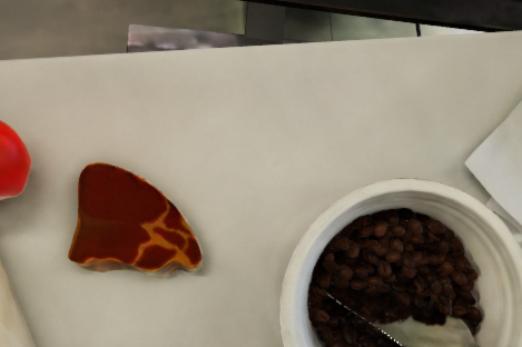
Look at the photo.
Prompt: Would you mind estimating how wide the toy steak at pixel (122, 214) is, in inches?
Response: 2.9 inches.

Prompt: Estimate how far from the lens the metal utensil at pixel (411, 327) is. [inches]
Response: 13.6 inches.

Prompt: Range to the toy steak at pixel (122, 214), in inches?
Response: 13.8 inches.

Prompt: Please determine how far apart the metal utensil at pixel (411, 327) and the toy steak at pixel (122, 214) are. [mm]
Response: 195 millimetres.

